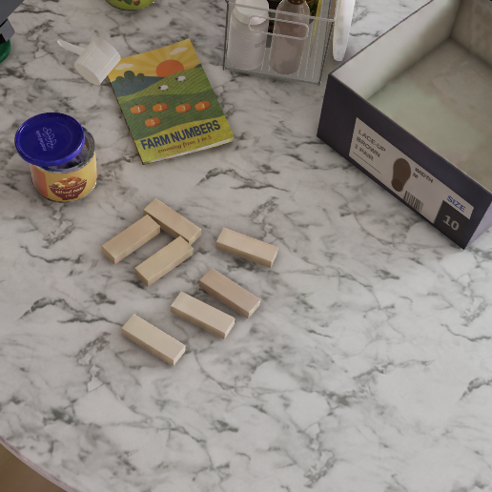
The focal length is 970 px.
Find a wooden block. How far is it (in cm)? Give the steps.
Position in the image: (171, 252)
Edge pixels: (139, 278), (188, 243)
Span in the image = sqrt((188 - 139)^2 + (278 - 243)^2) = 60 px
Actual span: about 7.8 cm
Depth = focal length * actual span / span in the image = 970 * 7.8 / 60 = 126.1 cm
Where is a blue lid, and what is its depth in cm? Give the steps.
Position in the image: (43, 143)
Edge pixels: (14, 139), (84, 139)
Span in the image = 84 - 14 = 70 px
Actual span: about 8.8 cm
Depth = focal length * actual span / span in the image = 970 * 8.8 / 70 = 121.9 cm
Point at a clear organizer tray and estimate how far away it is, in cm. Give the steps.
Position in the image: (246, 53)
Edge pixels: (225, 39), (328, 43)
Span in the image = sqrt((328 - 225)^2 + (43 - 39)^2) = 103 px
Actual span: about 14.4 cm
Depth = focal length * actual span / span in the image = 970 * 14.4 / 103 = 135.6 cm
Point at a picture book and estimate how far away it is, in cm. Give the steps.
Position in the image: (157, 95)
Edge pixels: (124, 121), (211, 86)
Span in the image = sqrt((211 - 124)^2 + (121 - 86)^2) = 94 px
Actual span: about 13.3 cm
Depth = focal length * actual span / span in the image = 970 * 13.3 / 94 = 137.2 cm
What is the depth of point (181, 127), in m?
1.319
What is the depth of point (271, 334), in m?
1.172
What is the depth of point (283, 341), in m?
1.168
